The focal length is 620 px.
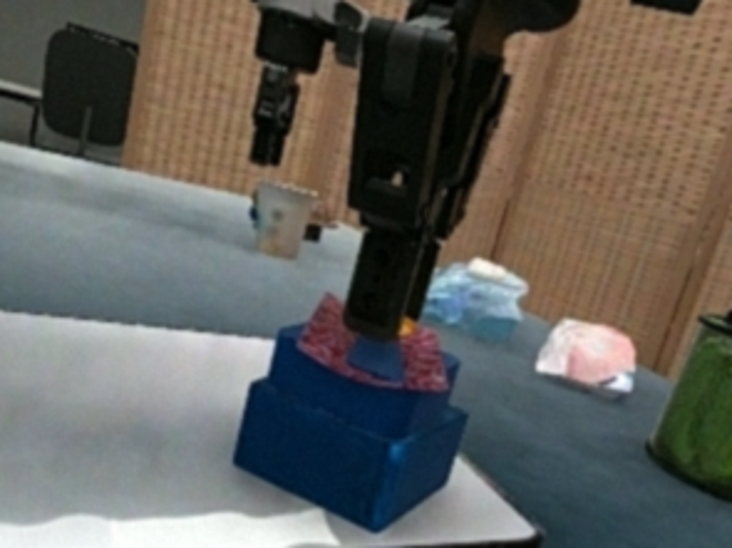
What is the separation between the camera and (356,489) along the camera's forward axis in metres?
0.225

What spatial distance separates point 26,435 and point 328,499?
0.116 metres

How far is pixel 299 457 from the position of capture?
23.4 cm

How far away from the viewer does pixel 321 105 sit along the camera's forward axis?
63.41 inches

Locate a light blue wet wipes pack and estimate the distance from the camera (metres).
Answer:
[485,303], 0.599 metres

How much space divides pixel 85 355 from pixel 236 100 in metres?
1.405

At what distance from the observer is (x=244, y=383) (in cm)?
33.5

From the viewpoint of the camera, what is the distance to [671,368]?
1.005 metres

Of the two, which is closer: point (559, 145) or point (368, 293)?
point (368, 293)

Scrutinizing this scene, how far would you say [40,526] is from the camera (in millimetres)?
186

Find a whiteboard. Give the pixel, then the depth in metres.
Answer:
(140, 457), 0.237 metres

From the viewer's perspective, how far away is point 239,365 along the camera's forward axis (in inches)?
14.10

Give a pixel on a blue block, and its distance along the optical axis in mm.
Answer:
[353,425], 225 mm

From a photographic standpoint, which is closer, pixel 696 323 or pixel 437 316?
pixel 437 316

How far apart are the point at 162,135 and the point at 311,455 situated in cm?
156.9

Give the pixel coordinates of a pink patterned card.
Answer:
[331, 333]

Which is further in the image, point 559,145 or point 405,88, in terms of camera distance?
point 559,145

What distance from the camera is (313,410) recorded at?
23.0 centimetres

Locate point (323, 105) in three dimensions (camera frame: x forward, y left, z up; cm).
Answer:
(160.7, 10.5, 42.2)

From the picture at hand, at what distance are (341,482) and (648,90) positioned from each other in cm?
114.2

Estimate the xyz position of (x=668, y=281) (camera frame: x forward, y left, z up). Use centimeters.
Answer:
(104.9, -52.0, -1.4)
